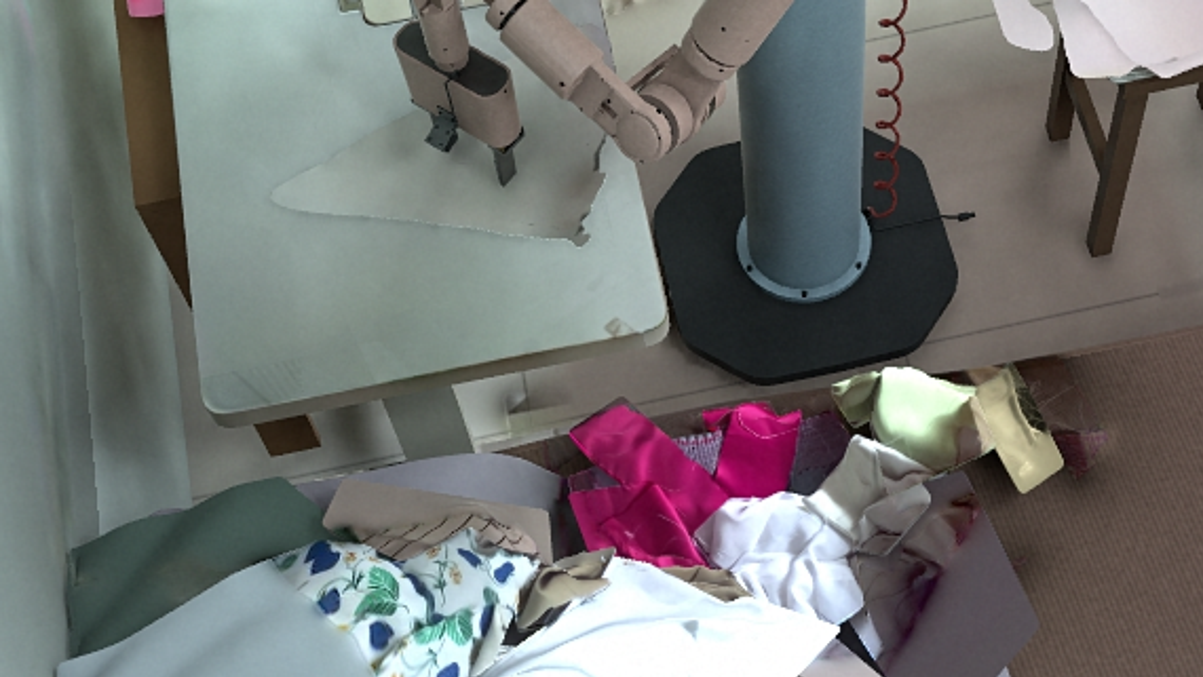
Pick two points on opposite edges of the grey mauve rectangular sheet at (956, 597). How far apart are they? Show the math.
Real span ≈ 20.9 cm
Edge pixels: (870, 653), (1010, 563)
Span in the image = sqrt((1010 - 870)^2 + (653 - 563)^2) = 166 px
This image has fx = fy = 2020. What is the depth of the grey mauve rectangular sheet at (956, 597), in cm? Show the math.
Depth = focal length * real span / span in the image = 2020 * 20.9 / 166 = 254.3 cm
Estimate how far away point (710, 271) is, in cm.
317.7
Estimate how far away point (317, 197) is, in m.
2.416
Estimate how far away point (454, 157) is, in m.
2.428
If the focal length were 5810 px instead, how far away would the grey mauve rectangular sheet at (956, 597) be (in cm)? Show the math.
Depth = focal length * real span / span in the image = 5810 * 20.9 / 166 = 731.5 cm
